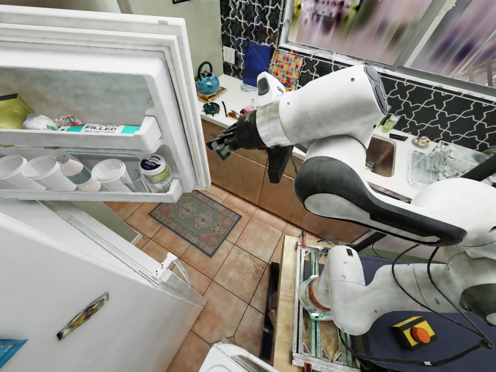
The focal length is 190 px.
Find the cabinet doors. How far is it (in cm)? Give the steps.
Pixel: (248, 173)
Edges: (224, 169), (262, 186)
Size in pixels = √((262 − 224)² + (186 − 169)²) = 42 px
Physical size ≈ 39.6 cm
Depth = focal length × physical size ÷ size in pixels = 190 × 39.6 ÷ 42 = 179.1 cm
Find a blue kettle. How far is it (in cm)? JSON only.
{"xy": [201, 87], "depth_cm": 143.6}
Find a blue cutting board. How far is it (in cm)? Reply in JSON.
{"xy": [261, 58], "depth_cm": 152.7}
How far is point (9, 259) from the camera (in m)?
0.21
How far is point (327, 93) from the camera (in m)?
0.25
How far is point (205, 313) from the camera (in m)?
1.43
